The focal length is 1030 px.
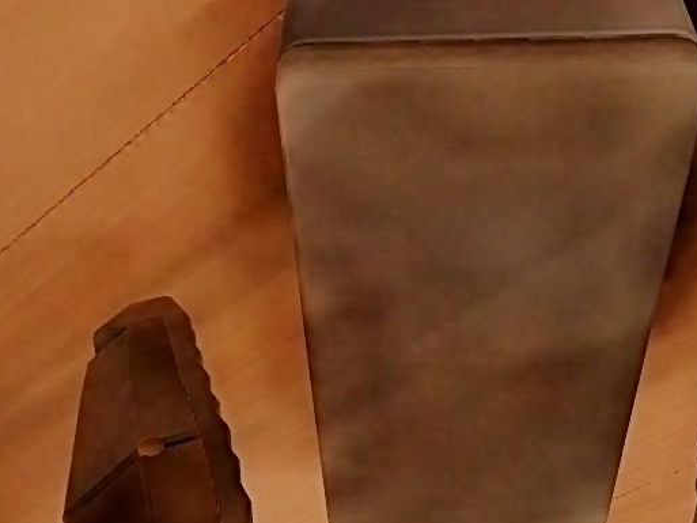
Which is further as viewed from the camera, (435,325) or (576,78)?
(435,325)

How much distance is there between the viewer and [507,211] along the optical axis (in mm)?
138

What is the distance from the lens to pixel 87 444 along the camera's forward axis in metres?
0.136

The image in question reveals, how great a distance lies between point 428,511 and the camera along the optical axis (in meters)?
0.192

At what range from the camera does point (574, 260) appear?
0.145 meters

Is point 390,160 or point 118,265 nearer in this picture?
point 390,160

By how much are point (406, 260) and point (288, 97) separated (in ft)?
0.104

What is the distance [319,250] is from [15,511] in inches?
5.99

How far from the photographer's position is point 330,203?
0.138 m

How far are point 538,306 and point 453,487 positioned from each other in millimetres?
49

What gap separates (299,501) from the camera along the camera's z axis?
253mm

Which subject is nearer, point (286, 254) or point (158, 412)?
point (158, 412)

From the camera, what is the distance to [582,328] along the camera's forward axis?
15.5 centimetres

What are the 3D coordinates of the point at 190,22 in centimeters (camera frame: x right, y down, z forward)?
(-2.4, -3.6, 15.8)

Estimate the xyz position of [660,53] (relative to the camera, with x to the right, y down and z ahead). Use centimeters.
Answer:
(3.7, -2.5, 12.2)

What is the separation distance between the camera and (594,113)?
12.7 centimetres

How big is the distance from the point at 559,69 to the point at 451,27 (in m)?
0.015

